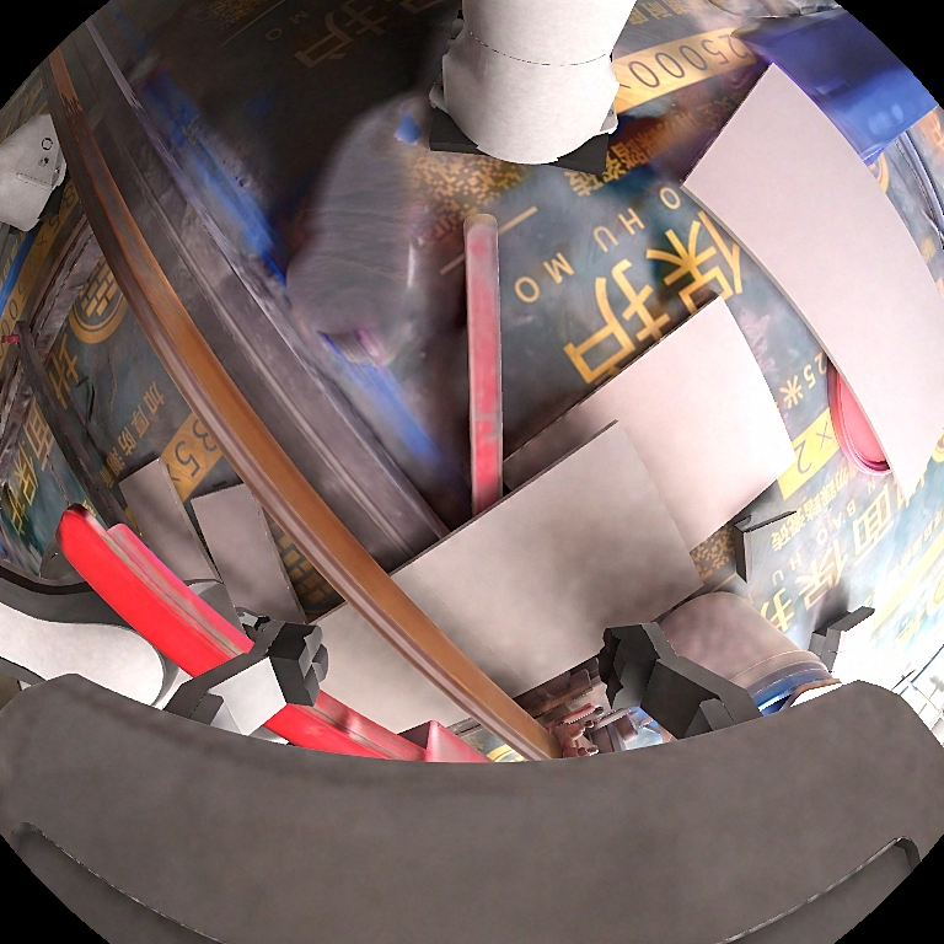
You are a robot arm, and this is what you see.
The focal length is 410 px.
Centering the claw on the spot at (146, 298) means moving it two hundred thirty-eight millimetres to the left and one hundred thirty-seven millimetres up.
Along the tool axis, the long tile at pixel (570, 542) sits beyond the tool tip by two hundred fifty-four millimetres.
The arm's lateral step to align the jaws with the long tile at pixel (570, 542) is ninety-seven millimetres to the right.
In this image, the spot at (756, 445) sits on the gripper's right.
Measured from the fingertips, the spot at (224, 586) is four hundred twelve millimetres away.
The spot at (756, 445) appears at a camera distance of three hundred ninety-one millimetres.
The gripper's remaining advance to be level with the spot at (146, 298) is one hundred fifty-seven millimetres.
